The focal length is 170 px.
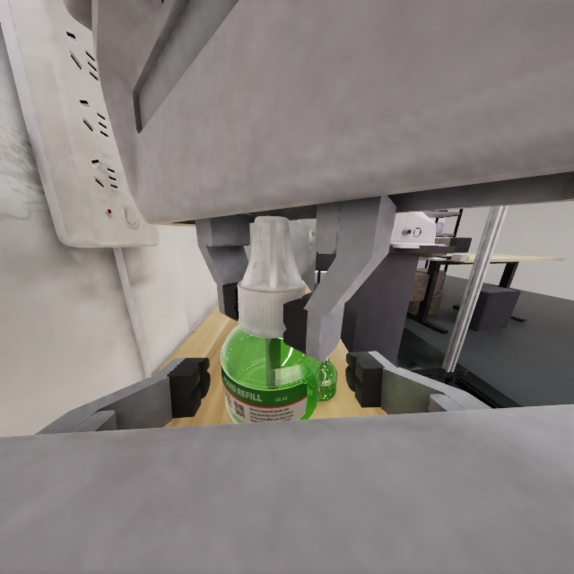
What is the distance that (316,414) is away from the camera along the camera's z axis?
7.50 inches

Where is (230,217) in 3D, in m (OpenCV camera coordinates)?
(-0.026, -0.032, 0.077)

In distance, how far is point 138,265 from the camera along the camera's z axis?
228 mm

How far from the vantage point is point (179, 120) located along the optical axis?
2.24 inches

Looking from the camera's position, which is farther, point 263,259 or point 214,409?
point 214,409

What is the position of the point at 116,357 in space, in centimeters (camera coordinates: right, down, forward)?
(-19.4, 8.0, 19.4)

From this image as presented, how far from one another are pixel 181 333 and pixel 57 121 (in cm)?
29.3

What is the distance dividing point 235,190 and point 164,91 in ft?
0.193

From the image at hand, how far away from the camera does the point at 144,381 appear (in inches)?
2.45

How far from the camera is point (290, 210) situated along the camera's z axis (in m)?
0.071

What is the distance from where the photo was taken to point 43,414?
0.436 ft

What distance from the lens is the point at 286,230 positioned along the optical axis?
61mm

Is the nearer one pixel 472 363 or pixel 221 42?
pixel 221 42

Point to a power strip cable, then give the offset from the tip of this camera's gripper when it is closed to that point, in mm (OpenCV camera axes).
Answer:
[146, 368], offset (-184, 68, 140)

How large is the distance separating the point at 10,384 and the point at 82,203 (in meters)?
0.139

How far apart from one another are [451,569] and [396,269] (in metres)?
0.496

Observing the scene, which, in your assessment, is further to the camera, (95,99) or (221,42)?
(95,99)

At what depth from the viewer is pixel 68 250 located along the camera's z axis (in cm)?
15.2
